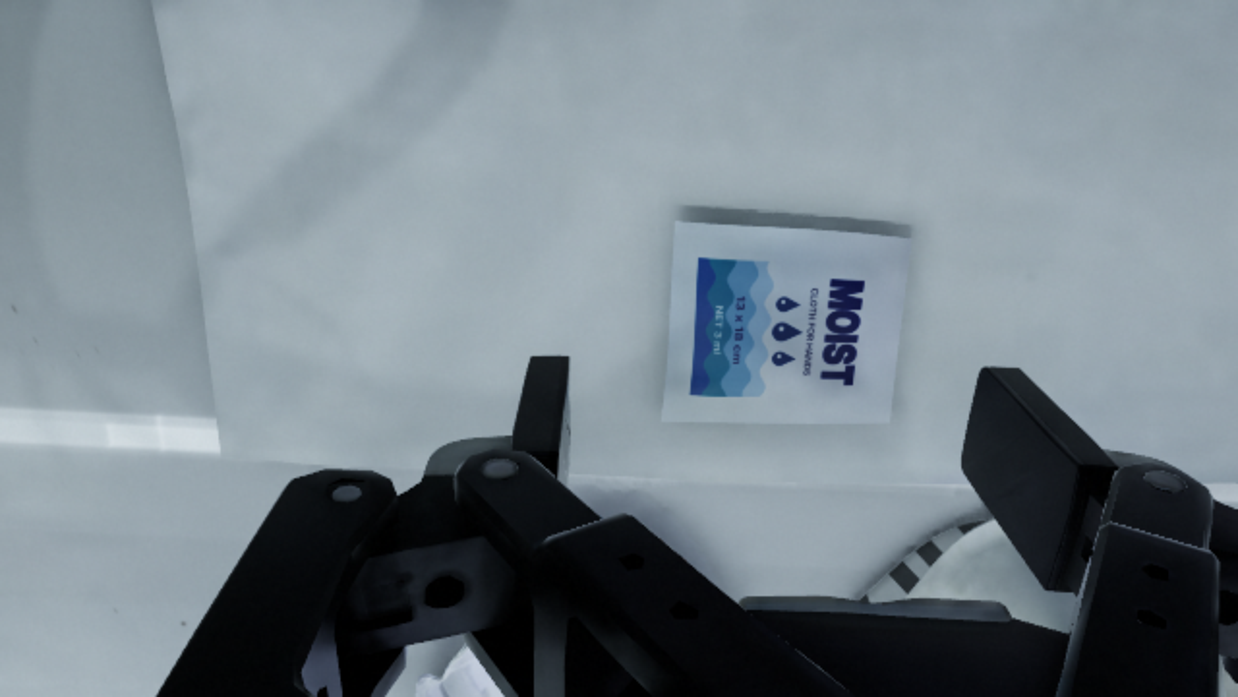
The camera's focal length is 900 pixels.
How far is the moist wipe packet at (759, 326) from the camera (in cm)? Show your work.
Actual size ≈ 5.8 cm
Endpoints: (669, 320), (899, 336)
Apparent size = √((899 − 669)² + (336 − 320)²) = 231 px
Distance = focal length × actual size ÷ apparent size = 900 × 5.8 ÷ 231 = 22.6 cm
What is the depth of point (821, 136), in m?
0.209
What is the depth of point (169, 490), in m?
0.248
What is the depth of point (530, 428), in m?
0.133
